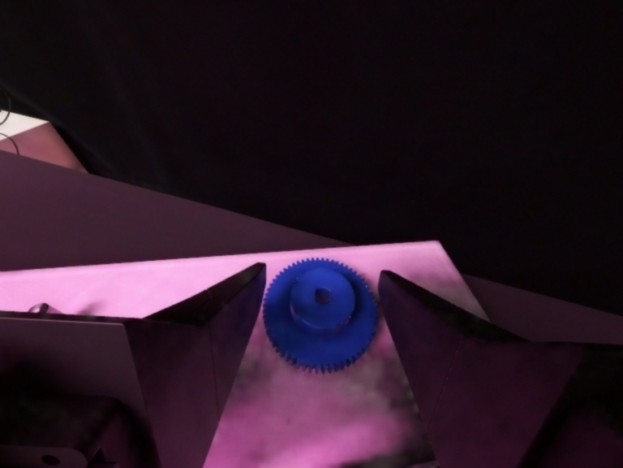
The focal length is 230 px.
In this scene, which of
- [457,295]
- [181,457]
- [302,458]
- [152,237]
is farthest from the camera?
[152,237]

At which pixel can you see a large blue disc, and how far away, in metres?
[336, 329], 0.112 metres

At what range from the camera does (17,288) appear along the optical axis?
131 mm

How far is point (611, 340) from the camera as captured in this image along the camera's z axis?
5.51 inches

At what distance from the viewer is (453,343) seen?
0.06 meters

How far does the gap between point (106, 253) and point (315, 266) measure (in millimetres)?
142

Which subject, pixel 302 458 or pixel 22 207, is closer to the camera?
pixel 302 458

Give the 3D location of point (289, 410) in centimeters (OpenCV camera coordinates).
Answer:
(-1.0, 7.8, 10.3)

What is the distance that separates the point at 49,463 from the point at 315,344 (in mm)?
91

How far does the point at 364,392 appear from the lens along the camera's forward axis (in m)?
0.11

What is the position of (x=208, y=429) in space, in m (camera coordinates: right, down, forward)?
(-0.028, 0.052, 0.062)

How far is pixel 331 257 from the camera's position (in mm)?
159

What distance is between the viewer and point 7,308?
12.4cm

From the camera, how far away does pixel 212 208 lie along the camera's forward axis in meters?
0.19

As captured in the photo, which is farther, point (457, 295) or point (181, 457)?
point (457, 295)

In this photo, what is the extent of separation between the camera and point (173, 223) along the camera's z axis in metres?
0.18

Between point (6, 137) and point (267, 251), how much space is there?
3.087 feet
